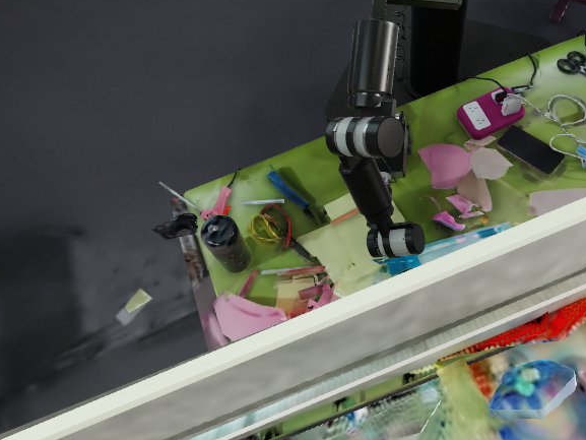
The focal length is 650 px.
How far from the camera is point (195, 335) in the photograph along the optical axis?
7.658ft

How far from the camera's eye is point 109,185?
266.7 centimetres

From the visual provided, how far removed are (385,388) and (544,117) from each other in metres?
0.774

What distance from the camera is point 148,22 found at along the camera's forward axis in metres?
3.021

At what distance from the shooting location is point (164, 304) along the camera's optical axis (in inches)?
94.67

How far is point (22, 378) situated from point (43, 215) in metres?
0.665

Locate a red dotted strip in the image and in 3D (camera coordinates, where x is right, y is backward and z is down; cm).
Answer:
(532, 328), at (49.8, -135.7, 22.6)

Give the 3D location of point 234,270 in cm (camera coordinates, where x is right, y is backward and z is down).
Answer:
(-13.9, -153.0, 12.0)

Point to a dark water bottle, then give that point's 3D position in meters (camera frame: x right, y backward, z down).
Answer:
(230, 254), at (-0.140, -1.441, 0.077)

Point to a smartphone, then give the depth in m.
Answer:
(518, 139), 1.578 m

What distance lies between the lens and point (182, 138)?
2712 millimetres

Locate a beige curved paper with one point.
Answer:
(494, 160)

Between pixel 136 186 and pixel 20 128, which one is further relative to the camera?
pixel 20 128

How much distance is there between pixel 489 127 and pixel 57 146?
192.6cm

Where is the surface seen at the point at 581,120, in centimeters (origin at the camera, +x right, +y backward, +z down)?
(69.4, -157.6, -23.9)

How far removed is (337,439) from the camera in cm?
134.0

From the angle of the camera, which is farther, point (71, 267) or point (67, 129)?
point (67, 129)

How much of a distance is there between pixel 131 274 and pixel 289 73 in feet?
3.516

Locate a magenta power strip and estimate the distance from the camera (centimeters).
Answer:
[479,127], 158.2 centimeters

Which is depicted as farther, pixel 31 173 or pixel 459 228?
pixel 31 173

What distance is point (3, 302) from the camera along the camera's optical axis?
2509mm

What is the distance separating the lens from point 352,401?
1.385 meters
